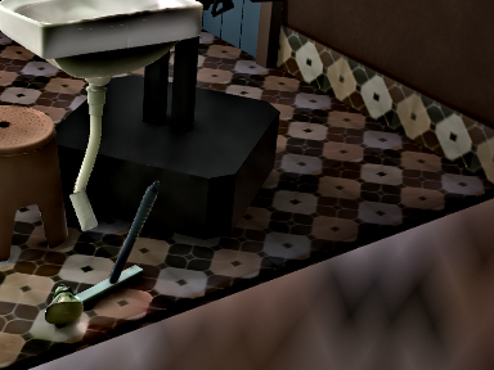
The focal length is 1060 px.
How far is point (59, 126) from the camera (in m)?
3.304
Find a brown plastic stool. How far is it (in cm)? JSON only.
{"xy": [3, 174], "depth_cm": 296.7}
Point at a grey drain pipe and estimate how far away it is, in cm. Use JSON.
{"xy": [80, 202], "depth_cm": 258.7}
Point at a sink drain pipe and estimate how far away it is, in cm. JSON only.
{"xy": [93, 100], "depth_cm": 257.6}
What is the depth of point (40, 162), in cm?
301.2
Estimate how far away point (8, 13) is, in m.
2.394
